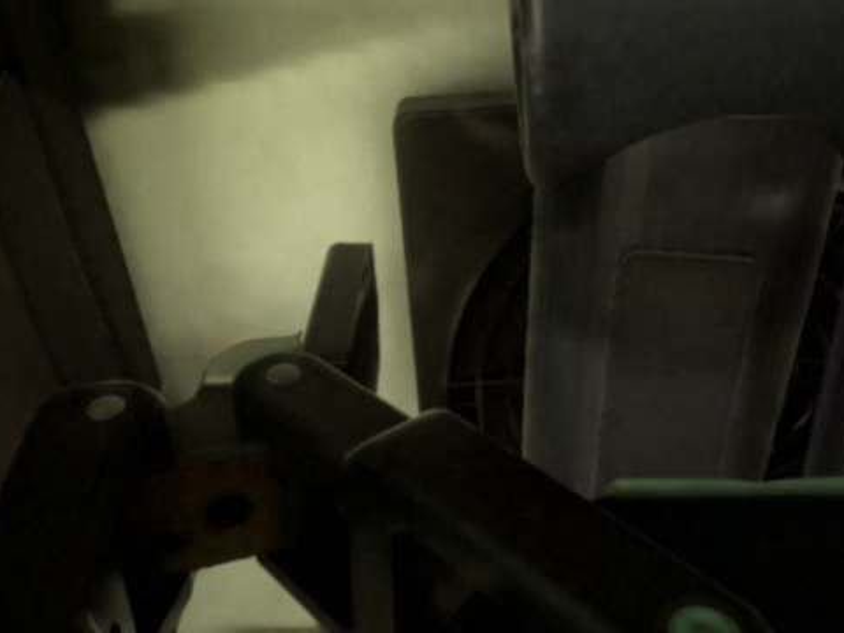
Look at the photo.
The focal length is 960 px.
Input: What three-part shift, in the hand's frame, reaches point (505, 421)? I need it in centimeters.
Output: Left 1.9 cm; down 5.4 cm; forward 2.9 cm
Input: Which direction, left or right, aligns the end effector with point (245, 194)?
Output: Left
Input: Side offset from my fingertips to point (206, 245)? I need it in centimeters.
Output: Left 8.2 cm
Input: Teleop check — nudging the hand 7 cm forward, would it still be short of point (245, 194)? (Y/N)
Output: N
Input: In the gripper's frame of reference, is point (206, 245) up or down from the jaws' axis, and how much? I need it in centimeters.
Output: Down 1.2 cm
